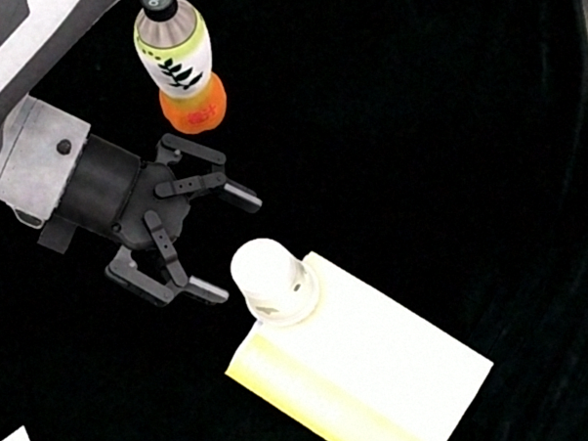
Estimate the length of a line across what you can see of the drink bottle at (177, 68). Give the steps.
True size ≈ 5.9 cm
Opposite edges: (152, 77), (211, 57)
Size in the image = √((211 - 152)² + (77 - 57)²) = 62 px
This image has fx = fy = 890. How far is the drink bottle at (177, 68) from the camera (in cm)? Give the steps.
Depth = focal length × true size / size in the image = 890 × 5.9 / 62 = 84.7 cm
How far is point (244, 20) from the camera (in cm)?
97.7
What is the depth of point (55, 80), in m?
0.960
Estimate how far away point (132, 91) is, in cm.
95.3
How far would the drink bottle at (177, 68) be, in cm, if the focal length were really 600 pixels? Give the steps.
Depth = focal length × true size / size in the image = 600 × 5.9 / 62 = 57.1 cm
